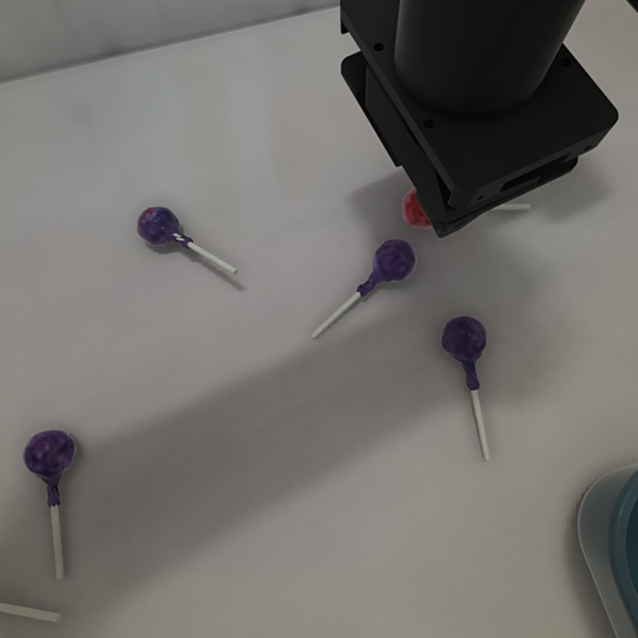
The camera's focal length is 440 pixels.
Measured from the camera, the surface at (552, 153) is 15 centimeters away.
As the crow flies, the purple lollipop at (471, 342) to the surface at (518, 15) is 16 centimeters.
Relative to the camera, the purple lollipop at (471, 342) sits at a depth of 25 centimeters.
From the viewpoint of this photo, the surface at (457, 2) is 12 centimeters away.
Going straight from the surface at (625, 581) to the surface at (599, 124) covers 18 centimeters.
